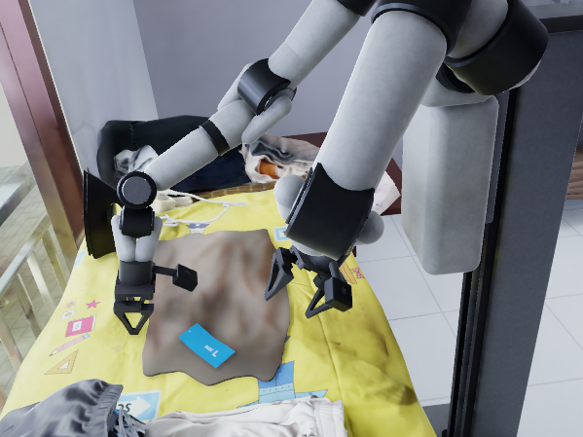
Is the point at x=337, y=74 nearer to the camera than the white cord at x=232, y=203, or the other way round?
the white cord at x=232, y=203

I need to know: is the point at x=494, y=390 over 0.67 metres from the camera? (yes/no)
yes

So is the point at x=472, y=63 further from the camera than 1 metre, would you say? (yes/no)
no

